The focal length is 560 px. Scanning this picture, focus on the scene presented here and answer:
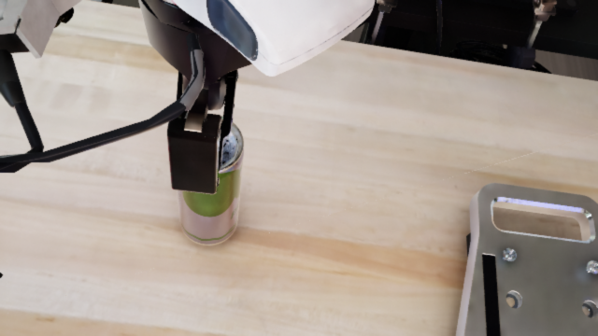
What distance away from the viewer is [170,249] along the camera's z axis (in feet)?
1.667

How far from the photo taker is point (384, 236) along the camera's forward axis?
54.4 cm

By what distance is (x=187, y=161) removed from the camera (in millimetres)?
321

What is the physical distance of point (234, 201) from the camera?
1.506ft

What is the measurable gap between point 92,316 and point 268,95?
28.5 centimetres

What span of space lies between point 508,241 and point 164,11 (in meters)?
0.378

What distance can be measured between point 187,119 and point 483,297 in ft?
1.035

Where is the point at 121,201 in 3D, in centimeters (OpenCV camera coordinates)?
(-16.6, 3.1, 52.6)

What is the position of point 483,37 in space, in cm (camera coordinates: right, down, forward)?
(22.9, -16.2, 70.0)

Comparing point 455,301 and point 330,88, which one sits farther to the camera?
point 330,88

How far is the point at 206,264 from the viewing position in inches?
19.90

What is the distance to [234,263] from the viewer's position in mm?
509

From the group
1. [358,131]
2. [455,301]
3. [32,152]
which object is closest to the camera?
[32,152]

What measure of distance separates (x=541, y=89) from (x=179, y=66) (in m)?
0.511

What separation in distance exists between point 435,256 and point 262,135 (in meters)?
0.211

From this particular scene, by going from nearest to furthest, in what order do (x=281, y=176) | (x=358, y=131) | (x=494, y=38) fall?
(x=281, y=176)
(x=358, y=131)
(x=494, y=38)

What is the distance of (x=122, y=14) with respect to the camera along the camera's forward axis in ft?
2.117

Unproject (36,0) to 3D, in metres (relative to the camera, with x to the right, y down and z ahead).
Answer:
(-0.115, -0.074, 0.248)

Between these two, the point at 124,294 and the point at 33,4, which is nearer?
the point at 33,4

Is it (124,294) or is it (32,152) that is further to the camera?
(124,294)

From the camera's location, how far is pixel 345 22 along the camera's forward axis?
24.4 centimetres

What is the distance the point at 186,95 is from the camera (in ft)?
0.831

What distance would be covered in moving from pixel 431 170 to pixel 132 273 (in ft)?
1.030
